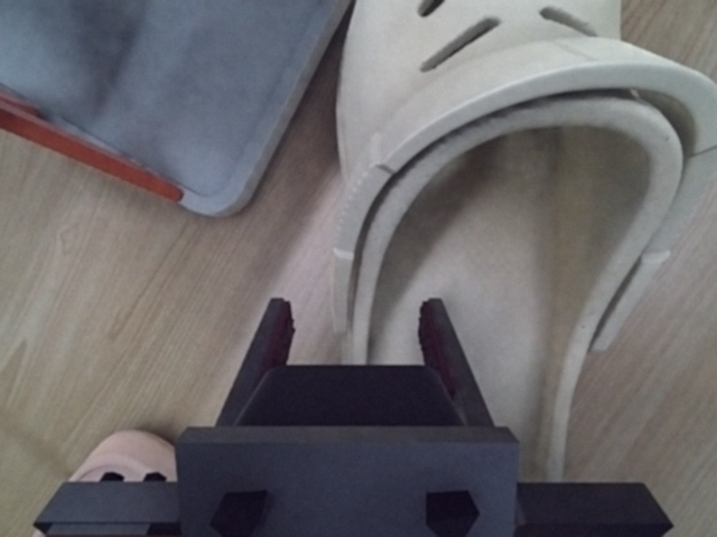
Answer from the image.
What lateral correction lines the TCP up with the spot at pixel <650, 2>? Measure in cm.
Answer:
Right 14.1 cm
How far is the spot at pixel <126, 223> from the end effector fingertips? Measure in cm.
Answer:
16.6 cm
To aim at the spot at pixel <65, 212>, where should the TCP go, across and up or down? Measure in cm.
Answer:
Left 18.6 cm, then up 0.6 cm
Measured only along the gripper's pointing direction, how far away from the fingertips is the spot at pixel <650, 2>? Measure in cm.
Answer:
10.1 cm
